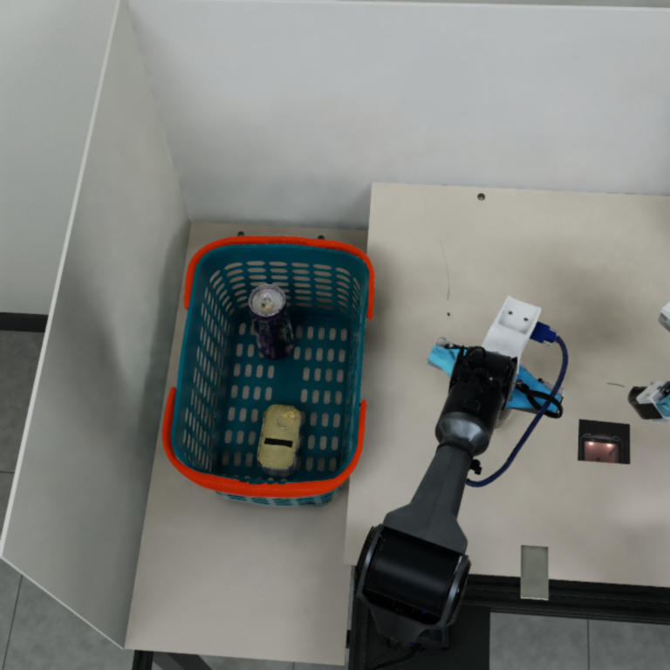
Operator: So how far is the purple can located at 276,314 from the teal basket located at 280,249 in meters? Return JSON.
Robot: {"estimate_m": 0.10}
Operator: Estimate the real-world distance between the point at 42,258 and the rectangular tin located at 275,452. Report lengths in meters. Return JSON.
Robot: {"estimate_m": 0.89}
Operator: Estimate depth: the rectangular tin located at 275,452. Report lengths in meters. Return JSON.
Robot: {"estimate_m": 1.58}
Operator: distance camera the purple can located at 276,314
Report lengths in meters. Return JSON.
Robot: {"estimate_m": 1.56}
Operator: Give me the range from the camera to the teal basket located at 280,249. Report lengths in meters. Return JSON.
Robot: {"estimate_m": 1.58}
